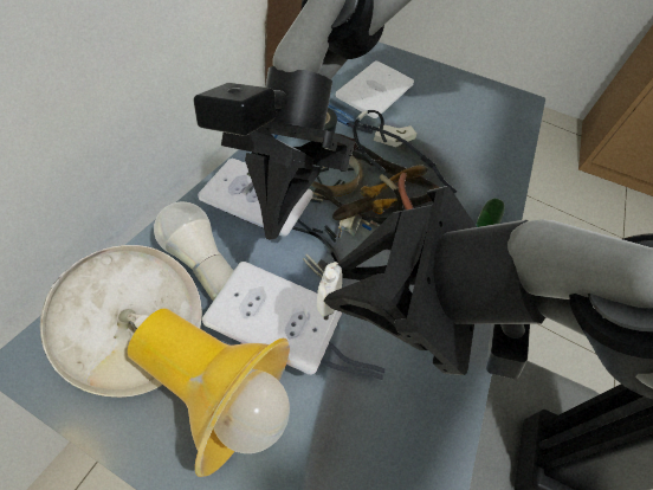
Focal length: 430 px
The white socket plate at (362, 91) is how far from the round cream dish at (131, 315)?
49.1 centimetres
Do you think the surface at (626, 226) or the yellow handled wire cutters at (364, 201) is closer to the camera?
the yellow handled wire cutters at (364, 201)
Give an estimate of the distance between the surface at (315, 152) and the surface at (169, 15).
44.2 centimetres
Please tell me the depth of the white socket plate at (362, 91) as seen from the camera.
67.9 centimetres
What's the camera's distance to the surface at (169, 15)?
64.6 centimetres
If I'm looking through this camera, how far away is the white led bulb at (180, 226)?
43.6 centimetres
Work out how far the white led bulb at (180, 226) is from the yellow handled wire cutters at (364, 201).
22.7 centimetres
